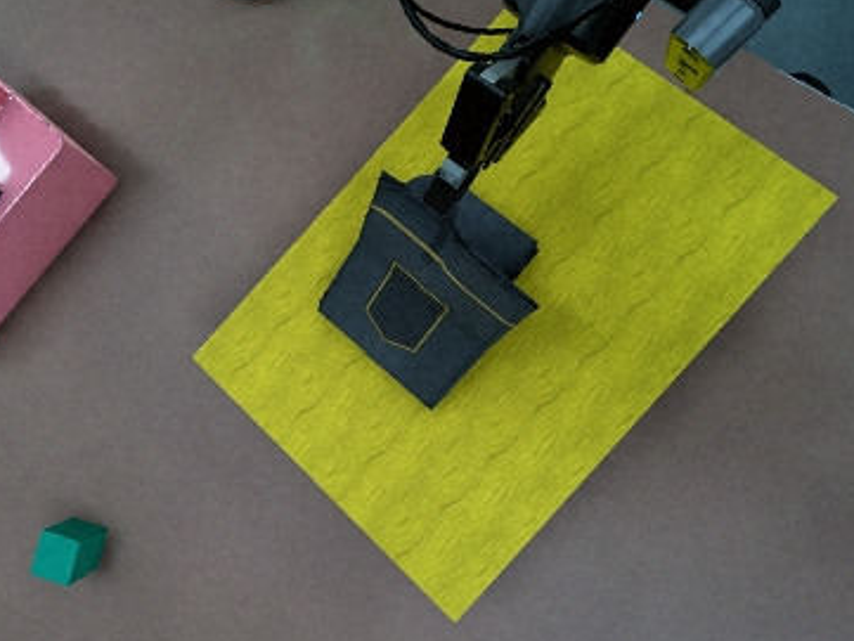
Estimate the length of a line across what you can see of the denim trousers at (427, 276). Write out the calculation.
Actual size: about 18.4 cm
Edges: (364, 350), (488, 205)
Size in pixels = sqrt((488 - 364)^2 + (350 - 205)^2) = 191 px
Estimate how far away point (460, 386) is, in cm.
46.8
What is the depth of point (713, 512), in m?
0.503
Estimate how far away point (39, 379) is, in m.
0.624
